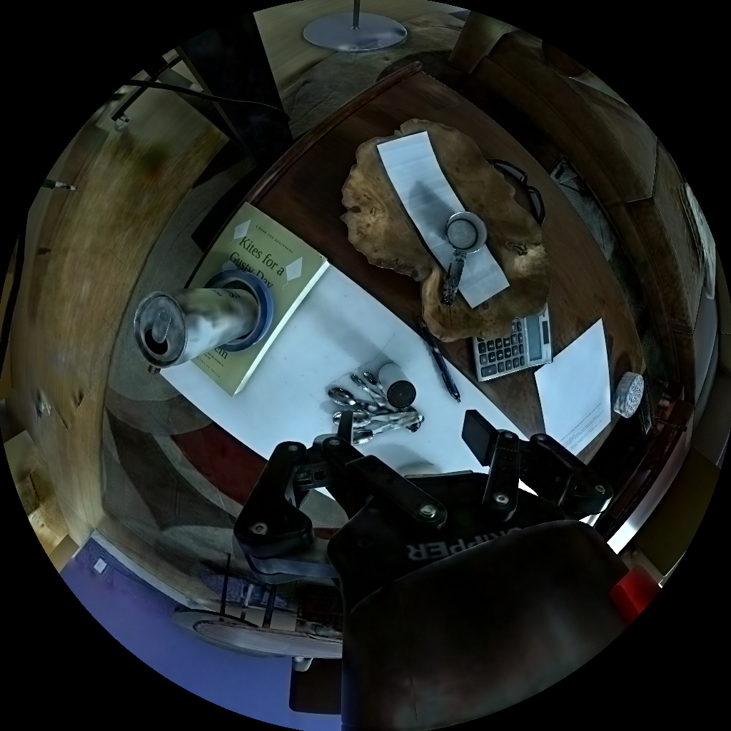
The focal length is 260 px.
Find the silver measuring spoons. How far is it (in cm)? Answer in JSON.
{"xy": [362, 420], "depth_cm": 35.4}
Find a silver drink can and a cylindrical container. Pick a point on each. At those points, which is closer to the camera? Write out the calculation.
Silver drink can: pixel (204, 324), depth ≈ 15.5 cm
Cylindrical container: pixel (397, 380), depth ≈ 26.5 cm
Depths: 15.5 < 26.5
Closer to the camera: silver drink can
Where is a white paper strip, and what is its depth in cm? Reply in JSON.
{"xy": [430, 194], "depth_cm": 27.6}
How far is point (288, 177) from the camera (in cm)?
27.1
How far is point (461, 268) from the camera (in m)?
0.28
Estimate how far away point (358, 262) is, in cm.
30.8
